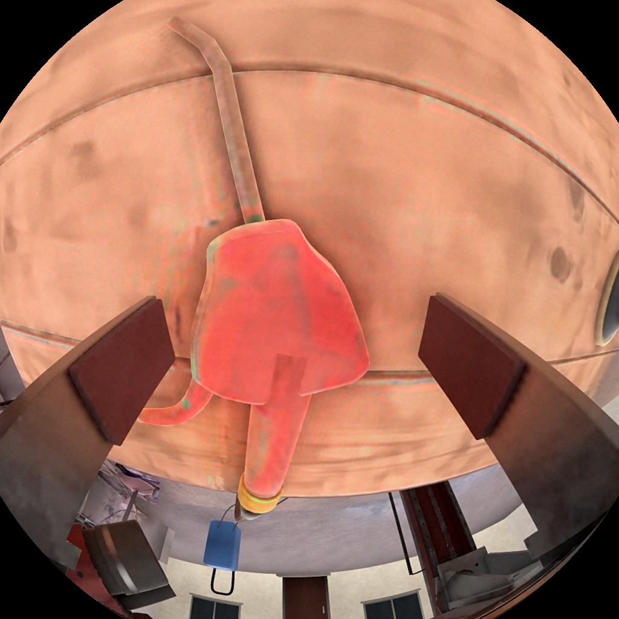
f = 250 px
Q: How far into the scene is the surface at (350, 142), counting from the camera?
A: approximately 7.1 centimetres
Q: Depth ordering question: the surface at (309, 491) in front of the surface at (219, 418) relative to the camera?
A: no
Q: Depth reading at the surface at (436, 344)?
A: approximately 7.0 centimetres
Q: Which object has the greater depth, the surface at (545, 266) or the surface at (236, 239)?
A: the surface at (545, 266)
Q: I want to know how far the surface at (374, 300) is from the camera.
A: approximately 9.4 centimetres
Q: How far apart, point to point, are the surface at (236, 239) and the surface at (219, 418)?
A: approximately 9.7 centimetres
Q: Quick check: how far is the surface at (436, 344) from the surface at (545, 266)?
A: approximately 9.7 centimetres
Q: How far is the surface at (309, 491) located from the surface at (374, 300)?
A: approximately 15.1 centimetres
